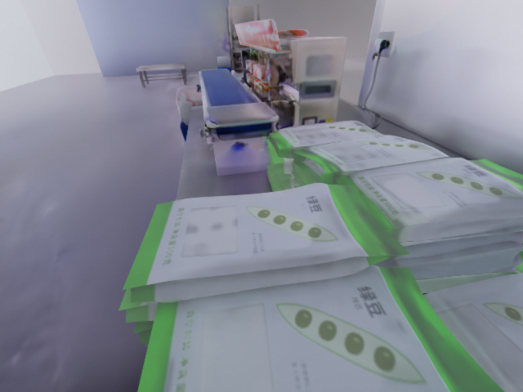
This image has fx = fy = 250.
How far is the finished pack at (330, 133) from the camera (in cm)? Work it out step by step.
Actual size ~ 21.6 cm
Opposite edges: (273, 147), (366, 125)
Size in the image = sqrt((366 - 273)**2 + (147 - 125)**2) = 96 px
Depth = focal length * actual size / size in the image = 250 * 21.6 / 96 = 56.2 cm
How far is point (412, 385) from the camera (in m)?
0.17
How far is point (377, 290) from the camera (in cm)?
23.4
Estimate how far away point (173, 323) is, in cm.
23.0
